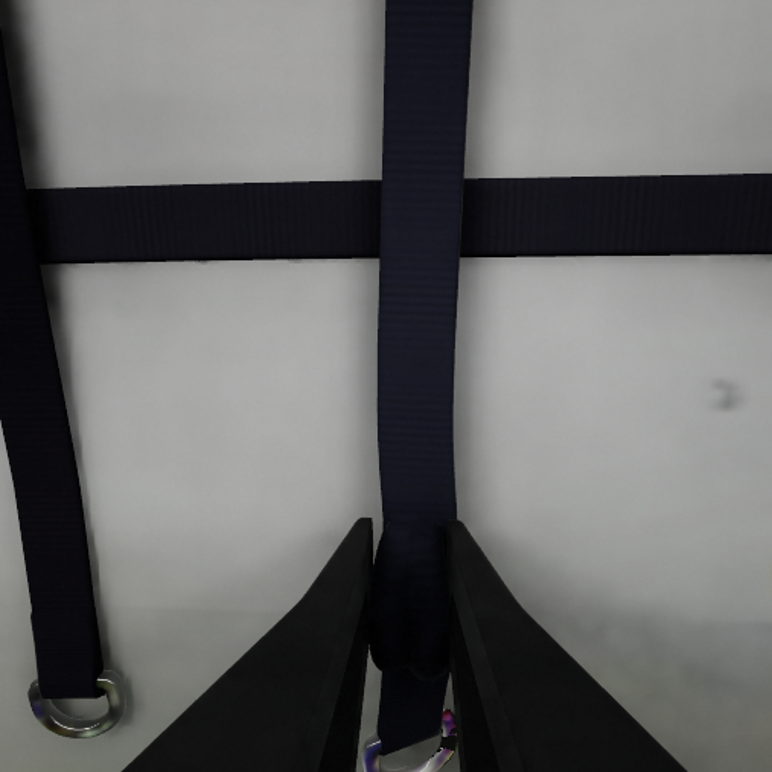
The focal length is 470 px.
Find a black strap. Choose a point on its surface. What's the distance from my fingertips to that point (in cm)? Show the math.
Where the fingertips would meet: pixel (409, 539), depth: about 10.7 cm
Black strap: pixel (440, 57), depth: about 9.0 cm
Ahead = object depth - fingertip depth = 9.0 - 10.7 = -1.7 cm
Right of the fingertips: about 0.5 cm
Down from the fingertips: about -9.9 cm
Straight-line distance = sqrt(ahead^2 + right^2 + down^2) = sqrt((-1.7)^2 + 0.5^2 + (-9.9)^2) = 10.1 cm
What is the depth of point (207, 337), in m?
0.111
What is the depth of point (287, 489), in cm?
11.7
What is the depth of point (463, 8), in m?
0.088
